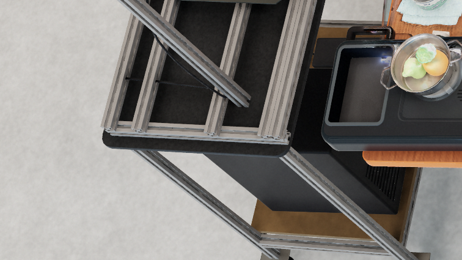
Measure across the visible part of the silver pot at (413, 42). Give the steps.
Physical size ≈ 9.9 cm
Edge pixels: (392, 57), (452, 71)
Size in pixels = sqrt((452 - 392)^2 + (71 - 57)^2) = 62 px
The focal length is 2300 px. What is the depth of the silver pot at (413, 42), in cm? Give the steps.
Distance from the camera = focal length * physical size / size in pixels = 2300 * 9.9 / 62 = 367.3 cm
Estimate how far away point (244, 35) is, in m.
3.804
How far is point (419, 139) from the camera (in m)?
3.548
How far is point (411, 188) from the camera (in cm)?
418.0
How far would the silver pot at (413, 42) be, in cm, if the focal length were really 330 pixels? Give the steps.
Distance from the camera = focal length * physical size / size in pixels = 330 * 9.9 / 62 = 52.7 cm
